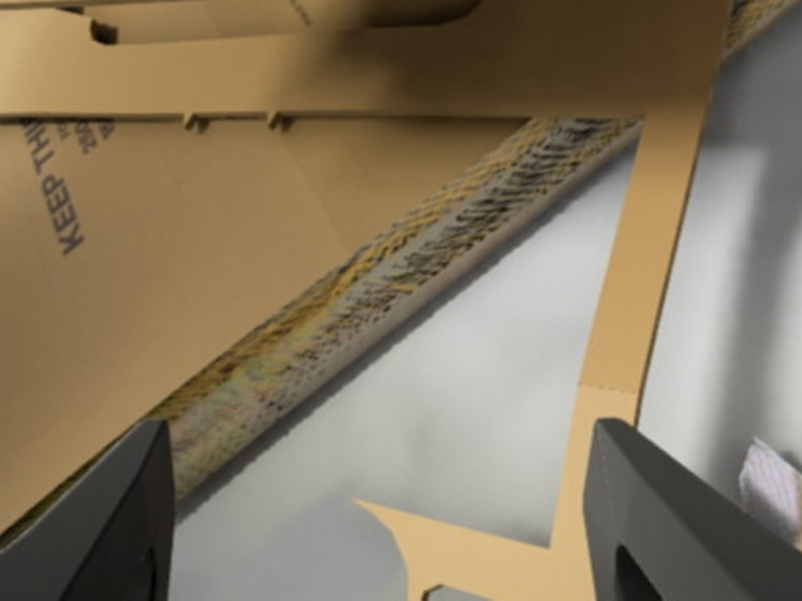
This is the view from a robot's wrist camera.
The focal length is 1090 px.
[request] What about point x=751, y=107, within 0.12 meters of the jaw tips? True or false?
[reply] false
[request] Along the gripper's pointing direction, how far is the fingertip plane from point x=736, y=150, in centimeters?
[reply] approximately 15.3 centimeters
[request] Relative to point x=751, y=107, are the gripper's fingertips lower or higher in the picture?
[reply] lower
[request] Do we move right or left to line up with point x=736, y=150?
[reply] right
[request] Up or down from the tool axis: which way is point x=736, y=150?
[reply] down
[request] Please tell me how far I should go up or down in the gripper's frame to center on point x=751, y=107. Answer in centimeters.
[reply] 2.5 centimeters down
